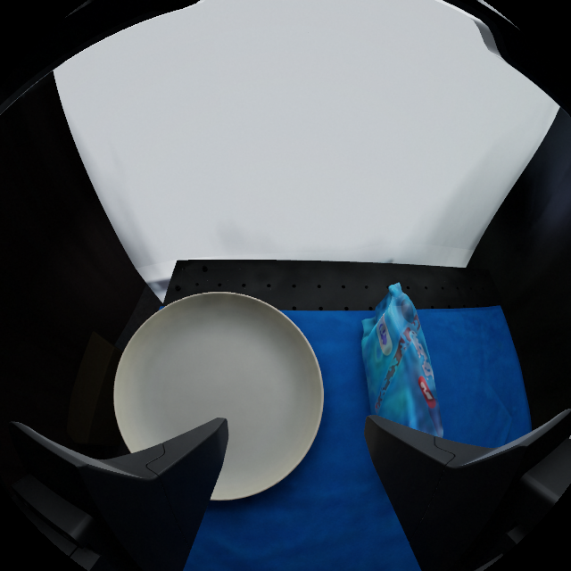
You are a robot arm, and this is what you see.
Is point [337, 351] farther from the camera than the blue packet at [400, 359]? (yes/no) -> Yes
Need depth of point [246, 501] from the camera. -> Approximately 15.0 cm
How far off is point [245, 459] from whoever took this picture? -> Approximately 17.2 cm
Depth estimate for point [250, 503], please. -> Approximately 14.9 cm
